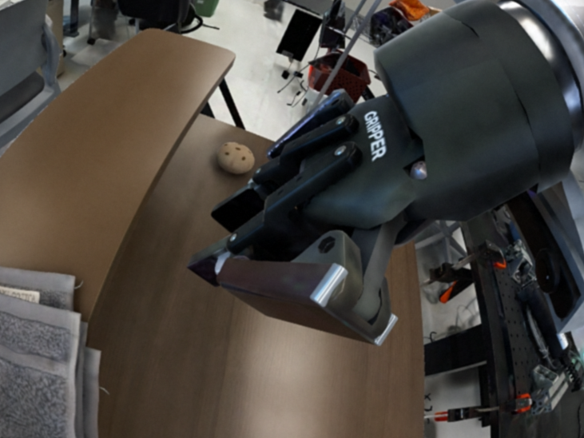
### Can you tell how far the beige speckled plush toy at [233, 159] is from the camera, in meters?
0.391m

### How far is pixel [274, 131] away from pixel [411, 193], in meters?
1.658m

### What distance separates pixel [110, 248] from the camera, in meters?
0.170m

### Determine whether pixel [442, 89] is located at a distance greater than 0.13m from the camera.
no

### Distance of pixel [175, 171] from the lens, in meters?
0.378m

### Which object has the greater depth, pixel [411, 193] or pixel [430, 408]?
pixel [430, 408]

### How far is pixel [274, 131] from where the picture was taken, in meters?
1.653m

